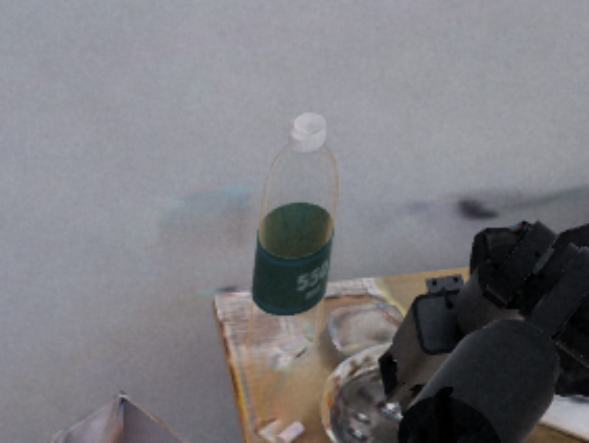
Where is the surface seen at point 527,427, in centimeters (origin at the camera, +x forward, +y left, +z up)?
(294.2, -14.8, -13.0)

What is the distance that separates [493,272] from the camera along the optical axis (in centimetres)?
309.4

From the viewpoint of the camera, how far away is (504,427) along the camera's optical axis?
9.543ft

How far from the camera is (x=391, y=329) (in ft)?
11.59

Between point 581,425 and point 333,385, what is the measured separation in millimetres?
188

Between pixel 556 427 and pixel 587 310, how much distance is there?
42.8cm

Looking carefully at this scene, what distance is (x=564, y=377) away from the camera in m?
3.46

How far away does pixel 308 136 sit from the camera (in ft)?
11.09

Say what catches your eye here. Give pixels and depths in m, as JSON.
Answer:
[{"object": "clear plastic water bottle", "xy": [293, 272], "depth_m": 3.449}]

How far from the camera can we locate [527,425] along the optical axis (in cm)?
294.1

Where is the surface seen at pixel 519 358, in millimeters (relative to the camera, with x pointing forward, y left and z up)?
(2954, -143, -87)

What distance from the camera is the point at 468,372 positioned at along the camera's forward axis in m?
2.93

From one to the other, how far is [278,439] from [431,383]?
1.767ft

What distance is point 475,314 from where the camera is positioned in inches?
124.40
